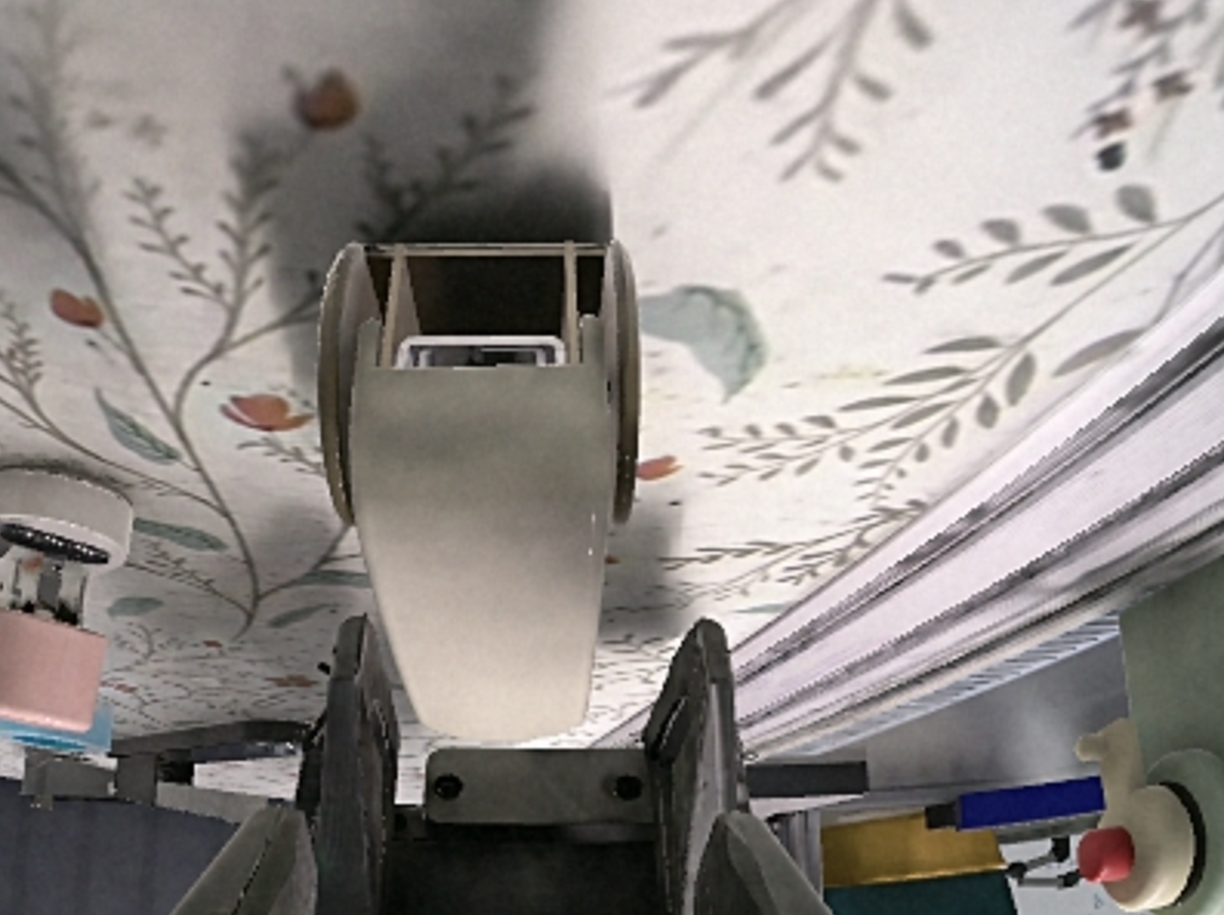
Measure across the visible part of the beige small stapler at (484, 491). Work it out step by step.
Real size ≈ 2.6 cm
Edge pixels: (330, 491), (634, 491)
Apparent size = 634 − 330 = 304 px
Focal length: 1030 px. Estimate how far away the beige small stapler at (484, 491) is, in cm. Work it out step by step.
Depth = focal length × real size ÷ apparent size = 1030 × 2.6 ÷ 304 = 8.8 cm
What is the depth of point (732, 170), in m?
0.090
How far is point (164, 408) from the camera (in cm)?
13.6
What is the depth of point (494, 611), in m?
0.093
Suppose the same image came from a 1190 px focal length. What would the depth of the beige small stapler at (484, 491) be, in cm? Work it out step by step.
Depth = focal length × real size ÷ apparent size = 1190 × 2.6 ÷ 304 = 10.2 cm
